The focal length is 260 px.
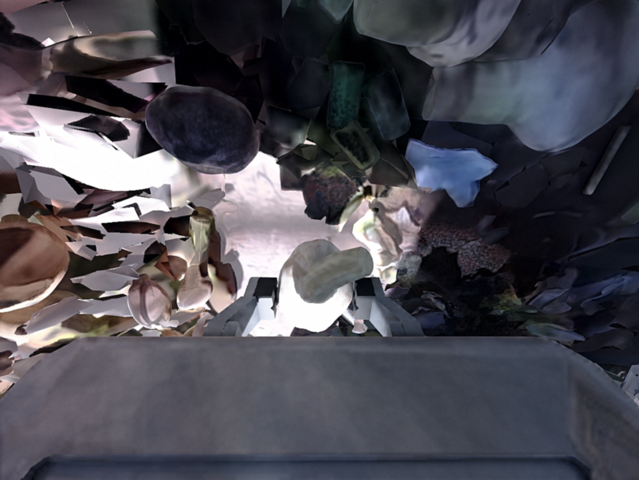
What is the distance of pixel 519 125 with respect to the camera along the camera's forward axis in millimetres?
133

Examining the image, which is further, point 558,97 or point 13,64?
point 558,97

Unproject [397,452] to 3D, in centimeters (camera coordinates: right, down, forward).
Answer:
(2.1, 5.7, 6.9)

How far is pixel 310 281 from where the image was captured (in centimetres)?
11.5

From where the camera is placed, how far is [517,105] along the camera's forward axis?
0.394 feet

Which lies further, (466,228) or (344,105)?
(466,228)

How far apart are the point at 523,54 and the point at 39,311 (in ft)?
0.86

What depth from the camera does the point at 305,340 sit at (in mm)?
98

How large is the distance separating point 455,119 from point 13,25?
0.19 meters

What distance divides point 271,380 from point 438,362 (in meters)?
0.06

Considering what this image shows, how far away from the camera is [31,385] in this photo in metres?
0.08

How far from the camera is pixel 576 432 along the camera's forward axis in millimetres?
72

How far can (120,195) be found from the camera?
0.511 ft

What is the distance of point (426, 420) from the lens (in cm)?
7.5

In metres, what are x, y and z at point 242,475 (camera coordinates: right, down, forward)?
(-0.020, 0.061, 0.066)

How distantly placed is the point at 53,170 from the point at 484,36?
8.14 inches

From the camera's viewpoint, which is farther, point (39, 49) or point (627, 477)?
point (39, 49)

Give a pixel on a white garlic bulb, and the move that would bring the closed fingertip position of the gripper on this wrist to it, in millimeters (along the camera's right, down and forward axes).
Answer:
(303,290), offset (-5, -2, -27)
